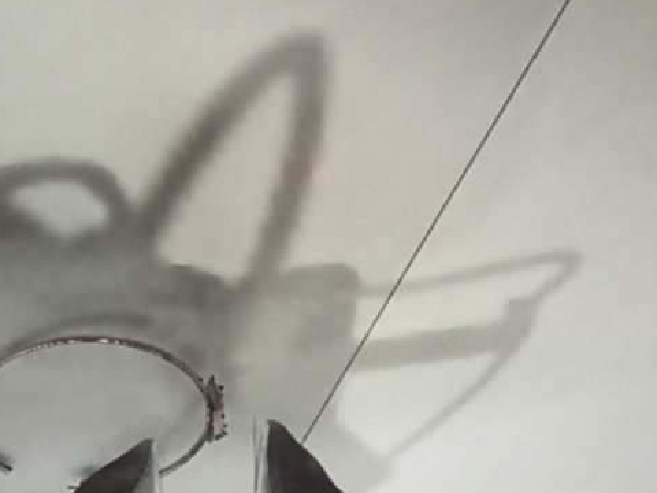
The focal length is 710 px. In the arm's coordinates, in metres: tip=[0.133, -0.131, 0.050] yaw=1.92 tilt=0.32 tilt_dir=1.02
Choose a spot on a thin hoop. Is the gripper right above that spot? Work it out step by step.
Thin hoop: at (207, 386)
Where the gripper would land: (199, 375)
Error right in the image ~ 0.001 m
Error up in the image ~ 0.005 m
Image right, in the arm's axes = (cos(yaw), sin(yaw)) = (cos(1.92), sin(1.92)) = (-0.342, 0.940)
Image up, in the arm's axes = (-sin(yaw), cos(yaw)) = (-0.940, -0.342)
Move = error right * image right + error up * image up = 0.001 * (-0.342, 0.940) + 0.005 * (-0.940, -0.342) = (-0.005, -0.001) m
New position = tip + move = (0.133, -0.131) + (-0.005, -0.001) = (0.128, -0.132) m
Length of the move = sqrt((-0.005)**2 + (-0.001)**2) = 0.005 m
Lined up (within 0.02 m)? 0.005 < 0.02, so yes
